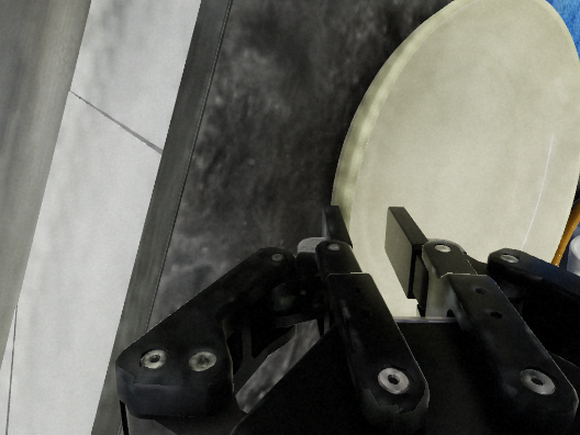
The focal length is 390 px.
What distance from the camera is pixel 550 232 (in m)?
0.296

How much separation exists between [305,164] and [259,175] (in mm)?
26

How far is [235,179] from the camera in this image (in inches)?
6.74

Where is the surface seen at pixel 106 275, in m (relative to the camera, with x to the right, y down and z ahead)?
(-0.120, 0.034, 0.264)

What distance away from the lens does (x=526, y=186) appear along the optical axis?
29.5 centimetres

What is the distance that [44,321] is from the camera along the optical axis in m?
0.468

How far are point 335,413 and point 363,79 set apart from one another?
0.160m

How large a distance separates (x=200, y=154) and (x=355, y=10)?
103 millimetres

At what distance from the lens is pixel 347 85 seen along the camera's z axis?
0.614ft

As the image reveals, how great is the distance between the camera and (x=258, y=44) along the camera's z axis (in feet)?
0.509

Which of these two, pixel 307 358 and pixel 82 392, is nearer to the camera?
pixel 307 358

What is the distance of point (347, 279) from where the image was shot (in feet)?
0.335

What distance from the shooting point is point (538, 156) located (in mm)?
287

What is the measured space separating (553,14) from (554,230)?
0.159 metres

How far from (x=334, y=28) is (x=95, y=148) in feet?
0.984

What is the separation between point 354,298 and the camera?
95 mm

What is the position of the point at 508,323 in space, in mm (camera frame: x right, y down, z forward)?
(46, 21, 87)

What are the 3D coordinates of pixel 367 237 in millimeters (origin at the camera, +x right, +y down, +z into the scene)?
(43, 8, 219)

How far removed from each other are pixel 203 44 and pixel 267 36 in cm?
2.8
